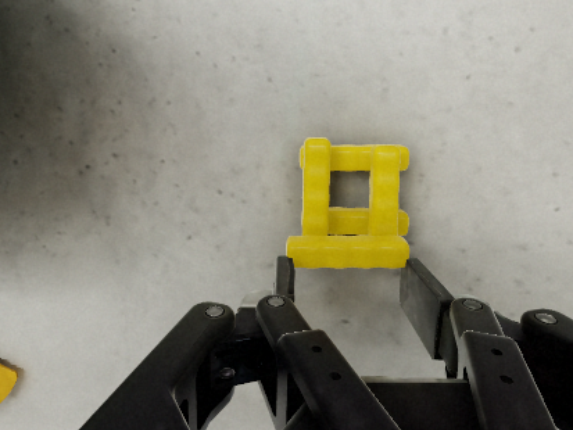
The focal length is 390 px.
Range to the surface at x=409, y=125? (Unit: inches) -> About 7.3 in.
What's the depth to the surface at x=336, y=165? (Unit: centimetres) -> About 17.9 cm.
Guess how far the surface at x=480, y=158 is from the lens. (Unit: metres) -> About 0.191 m.
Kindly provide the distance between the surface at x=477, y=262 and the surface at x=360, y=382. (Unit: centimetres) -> About 14.4 cm.
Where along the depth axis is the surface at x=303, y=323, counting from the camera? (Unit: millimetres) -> About 115 mm.
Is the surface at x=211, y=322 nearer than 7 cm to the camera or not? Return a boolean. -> False
